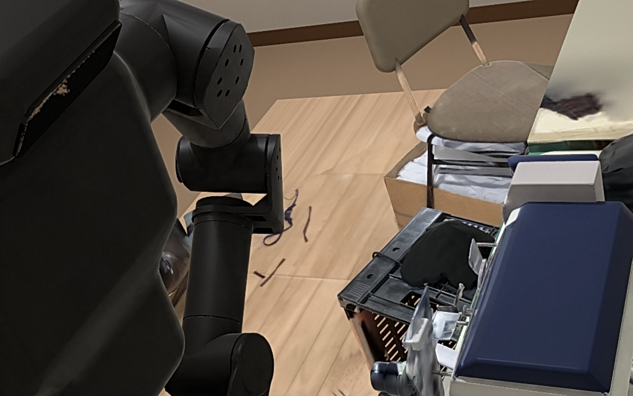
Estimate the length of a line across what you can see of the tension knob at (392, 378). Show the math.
Real size: about 4.0 cm
Edges: (370, 378), (416, 378)
Apparent size = 416 - 370 = 46 px
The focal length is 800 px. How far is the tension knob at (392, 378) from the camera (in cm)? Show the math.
Distance from the camera = focal length * real size / apparent size = 800 * 4.0 / 46 = 69.6 cm
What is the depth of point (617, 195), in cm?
119.9
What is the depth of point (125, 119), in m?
0.610
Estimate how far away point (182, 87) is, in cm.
70.7
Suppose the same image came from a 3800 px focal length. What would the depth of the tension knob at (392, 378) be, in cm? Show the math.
Distance from the camera = focal length * real size / apparent size = 3800 * 4.0 / 46 = 330.4 cm
